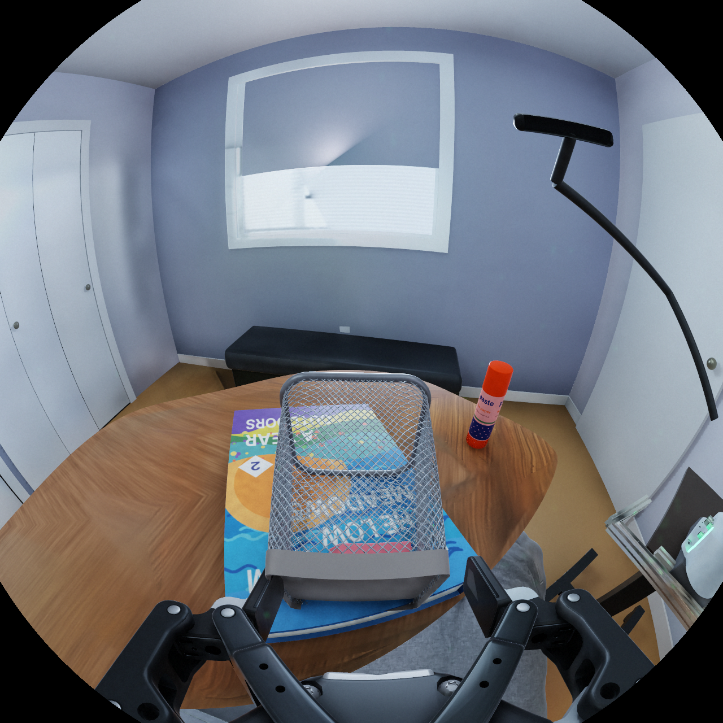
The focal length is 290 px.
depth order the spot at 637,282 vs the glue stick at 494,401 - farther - The spot at 637,282
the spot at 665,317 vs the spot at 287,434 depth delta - 65.6 centimetres
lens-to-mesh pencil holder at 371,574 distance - 8.9 centimetres
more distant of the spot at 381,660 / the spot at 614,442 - The spot at 614,442
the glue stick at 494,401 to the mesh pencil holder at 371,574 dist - 23.7 centimetres
